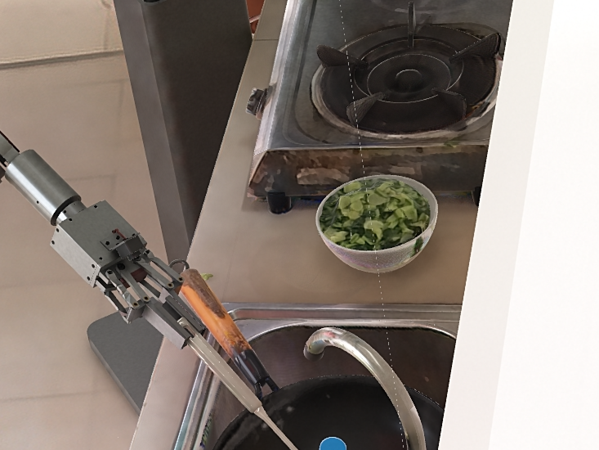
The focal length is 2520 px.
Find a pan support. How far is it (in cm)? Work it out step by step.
Pixel: (475, 65)
Endpoints: (321, 76), (497, 60)
Size in pixels = sqrt((497 - 321)^2 + (76 - 60)^2) = 177 px
Actual size: about 23.7 cm
Depth = focal length * actual size / size in pixels = 2520 * 23.7 / 177 = 337.4 cm
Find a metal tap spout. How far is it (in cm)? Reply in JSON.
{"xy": [315, 351], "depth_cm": 271.8}
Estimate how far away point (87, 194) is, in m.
4.60
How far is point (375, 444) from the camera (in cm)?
314.6
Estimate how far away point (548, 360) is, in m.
2.40
